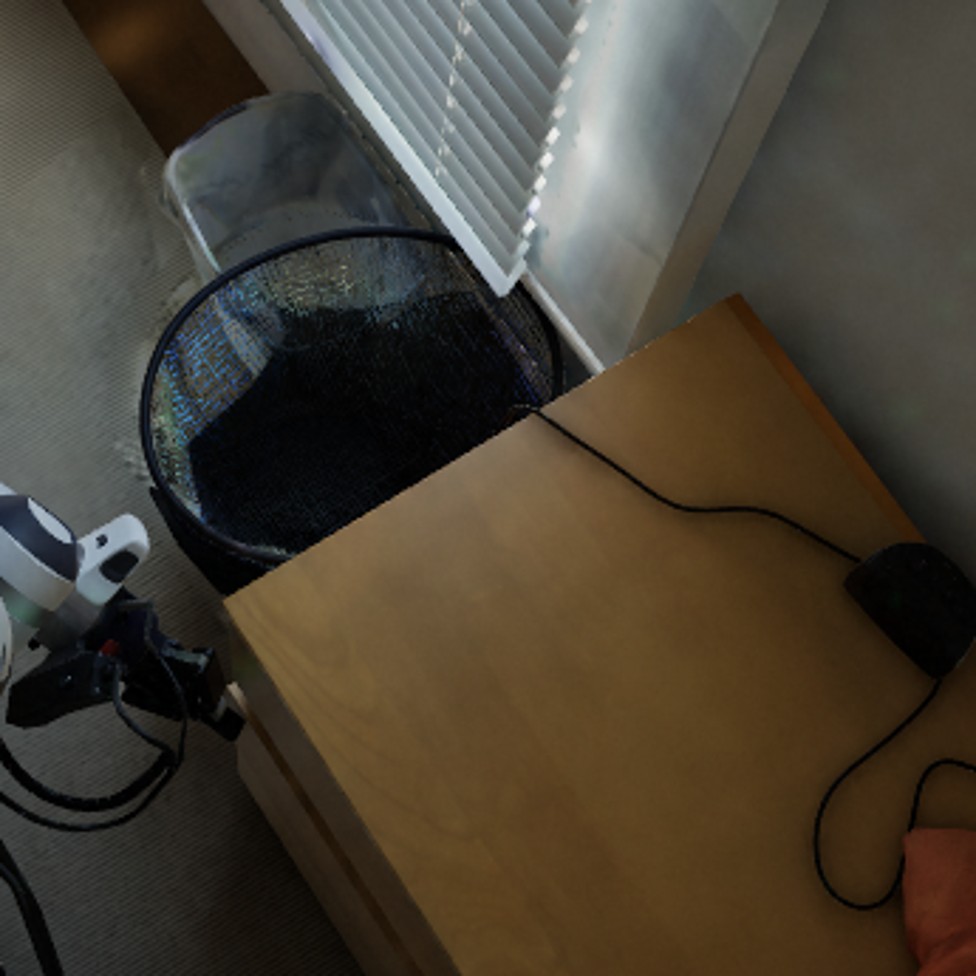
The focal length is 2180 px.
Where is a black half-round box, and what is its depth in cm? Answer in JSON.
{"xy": [898, 601], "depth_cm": 160.5}
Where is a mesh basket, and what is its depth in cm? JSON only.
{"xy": [253, 553], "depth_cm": 195.0}
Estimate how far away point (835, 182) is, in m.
1.541
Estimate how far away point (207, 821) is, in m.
2.350
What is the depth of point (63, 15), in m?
2.645
